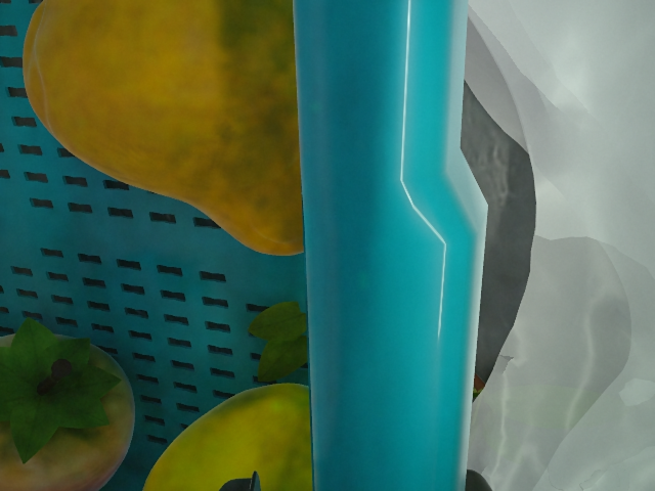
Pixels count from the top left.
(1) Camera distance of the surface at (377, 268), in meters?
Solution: 0.060 m.
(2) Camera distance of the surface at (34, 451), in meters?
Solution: 0.180 m.
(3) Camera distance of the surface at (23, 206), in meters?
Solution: 0.215 m.
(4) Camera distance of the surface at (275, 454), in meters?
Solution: 0.173 m.
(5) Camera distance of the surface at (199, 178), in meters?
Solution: 0.132 m.
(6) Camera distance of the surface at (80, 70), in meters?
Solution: 0.113 m.
